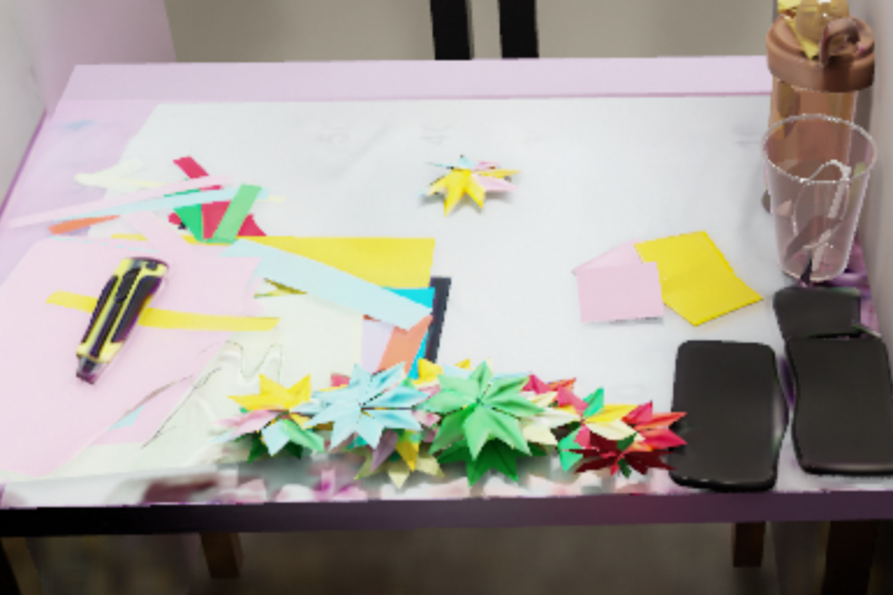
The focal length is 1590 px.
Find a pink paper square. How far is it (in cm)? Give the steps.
Pixel: (604, 290)
Edges: (578, 295), (659, 288)
Span in pixels = sqrt((659 - 578)^2 + (295 - 288)^2) = 81 px
Physical span: about 7.1 cm
Depth = focal length * physical span / span in pixels = 1590 * 7.1 / 81 = 139.4 cm
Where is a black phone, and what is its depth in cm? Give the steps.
Pixel: (720, 452)
Edges: (671, 410), (788, 421)
Span in pixels = sqrt((788 - 671)^2 + (421 - 410)^2) = 118 px
Physical span: about 9.4 cm
Depth = focal length * physical span / span in pixels = 1590 * 9.4 / 118 = 126.7 cm
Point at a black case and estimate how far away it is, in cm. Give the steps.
Pixel: (850, 406)
Edges: (794, 387), (890, 374)
Span in pixels = sqrt((890 - 794)^2 + (387 - 374)^2) = 97 px
Physical span: about 8.3 cm
Depth = focal length * physical span / span in pixels = 1590 * 8.3 / 97 = 136.1 cm
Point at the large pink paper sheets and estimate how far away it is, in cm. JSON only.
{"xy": [15, 408], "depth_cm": 126.3}
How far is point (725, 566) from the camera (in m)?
2.172
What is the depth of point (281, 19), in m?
3.272
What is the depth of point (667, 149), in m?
1.564
